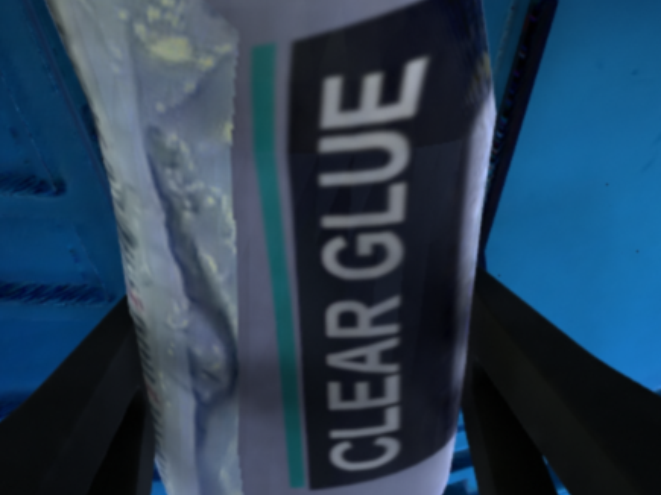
Where along the depth axis is the spot at (x=3, y=113), counting from the camera?

108 mm.

Where along the depth axis is the spot at (x=73, y=465), counting from the camera?

77 mm.

Where along the depth axis is the spot at (x=421, y=79), counting from the camera?

76 mm.

Where along the depth axis is the spot at (x=186, y=421), counting from the camera?

105 mm.

Where along the depth axis is the spot at (x=17, y=29), counting from the camera?

96 mm.

Where along the depth axis is the spot at (x=287, y=189), counting from the camera?

78 mm.

